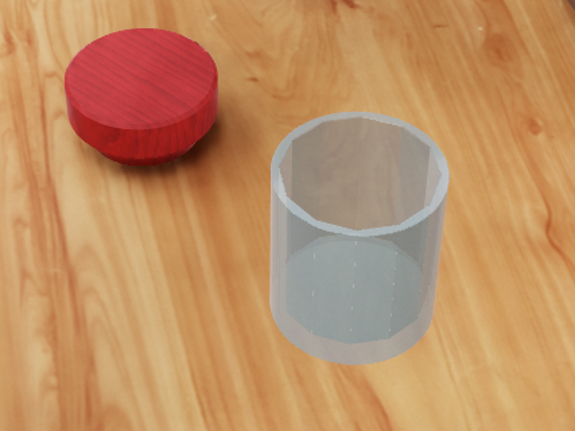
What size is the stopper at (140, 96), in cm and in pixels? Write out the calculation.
Actual span ≈ 5.8 cm
Edge pixels: (66, 96), (217, 96)
Span in pixels = 217 - 66 = 151 px
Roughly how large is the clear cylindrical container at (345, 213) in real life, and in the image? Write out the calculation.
Actual span ≈ 8.8 cm
Edge pixels: (357, 364), (360, 111)
Span in pixels = sqrt((360 - 357)^2 + (364 - 111)^2) = 253 px
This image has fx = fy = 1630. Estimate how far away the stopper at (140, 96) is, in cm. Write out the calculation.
Depth = focal length * actual span / span in pixels = 1630 * 5.8 / 151 = 62.6 cm
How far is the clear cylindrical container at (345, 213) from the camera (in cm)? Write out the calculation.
Depth = focal length * actual span / span in pixels = 1630 * 8.8 / 253 = 56.7 cm
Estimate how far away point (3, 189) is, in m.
0.631
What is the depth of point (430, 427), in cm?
55.2
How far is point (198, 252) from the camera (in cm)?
60.8
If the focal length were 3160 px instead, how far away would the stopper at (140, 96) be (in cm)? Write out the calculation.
Depth = focal length * actual span / span in pixels = 3160 * 5.8 / 151 = 121.4 cm
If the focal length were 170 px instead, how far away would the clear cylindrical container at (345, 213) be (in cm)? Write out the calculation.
Depth = focal length * actual span / span in pixels = 170 * 8.8 / 253 = 5.9 cm
